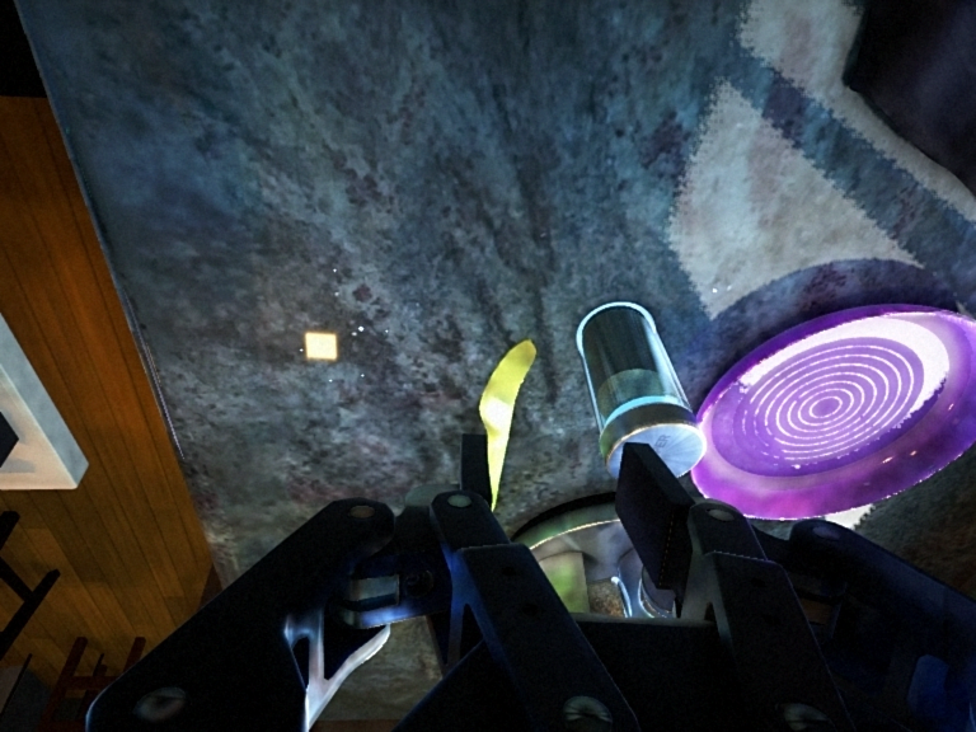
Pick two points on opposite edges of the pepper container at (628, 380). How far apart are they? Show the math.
Physical size ≈ 4.1 cm
Edges: (584, 373), (667, 353)
Size in pixels = sqrt((667 - 584)^2 + (373 - 353)^2) = 85 px
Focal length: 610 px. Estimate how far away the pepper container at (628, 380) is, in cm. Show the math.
Distance = focal length * physical size / size in pixels = 610 * 4.1 / 85 = 29.4 cm
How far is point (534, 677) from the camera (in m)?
0.071
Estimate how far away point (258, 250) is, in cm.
29.6
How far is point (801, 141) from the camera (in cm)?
27.3
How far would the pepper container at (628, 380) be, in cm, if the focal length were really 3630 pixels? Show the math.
Distance = focal length * physical size / size in pixels = 3630 * 4.1 / 85 = 175.1 cm
